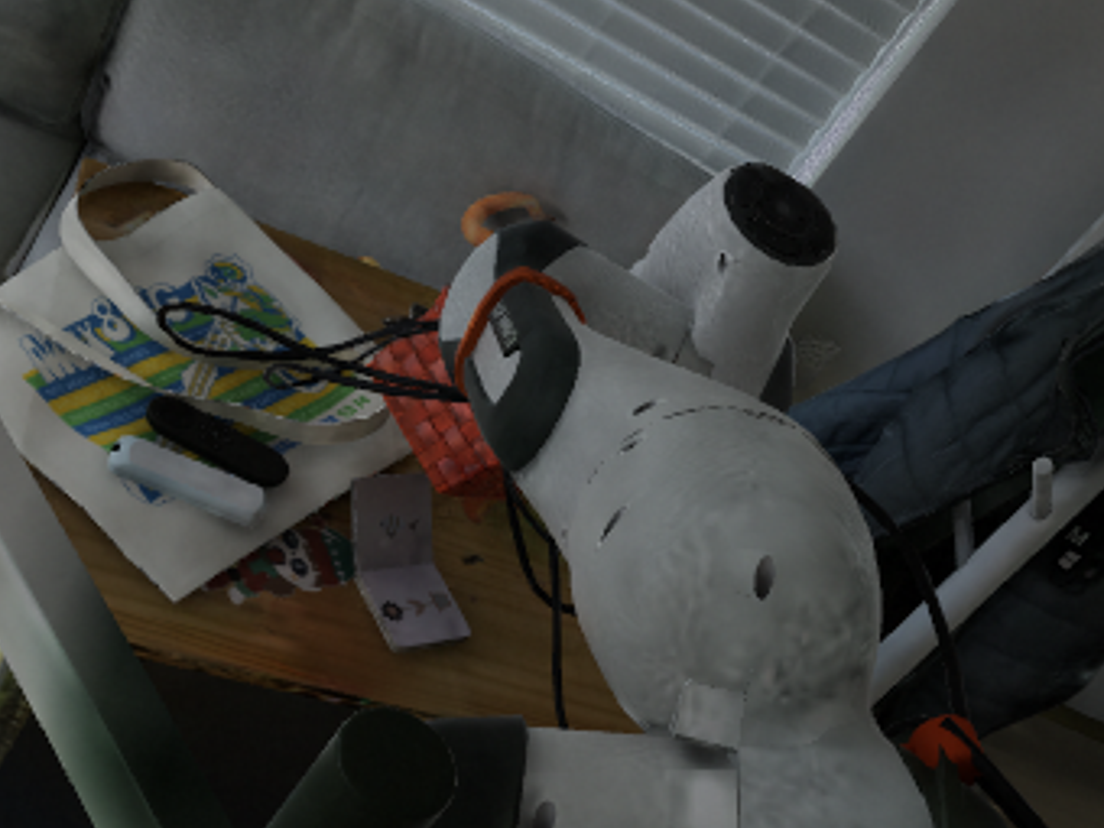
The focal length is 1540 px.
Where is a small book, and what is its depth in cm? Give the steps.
Pixel: (401, 534)
Opposite edges: (377, 474), (424, 649)
Apparent size = sqrt((424 - 377)**2 + (649 - 474)**2) = 181 px
Real size ~ 13.6 cm
Distance from the camera = focal length * real size / apparent size = 1540 * 13.6 / 181 = 115.7 cm
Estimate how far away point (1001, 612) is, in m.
1.480
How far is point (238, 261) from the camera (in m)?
1.311
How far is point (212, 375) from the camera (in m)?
1.202
